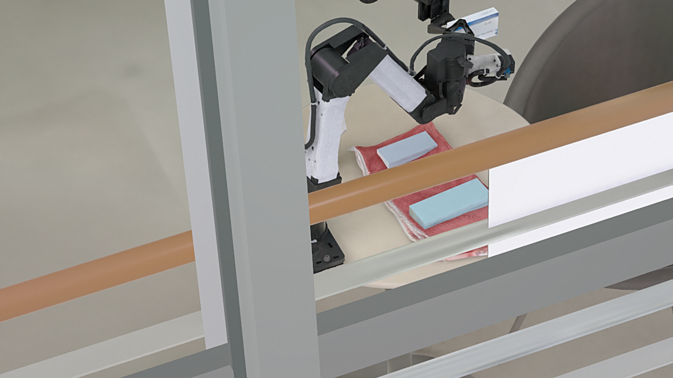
Check whether the distance from the camera to the surface at <465, 77> is below 2 m. (yes/no)
no

Check whether the distance from the camera to the surface at <539, 203> is below 2 m. (yes/no)
no

Check whether the distance from the camera to the surface at <603, 209> is below 8.1 m. (yes/no)
yes

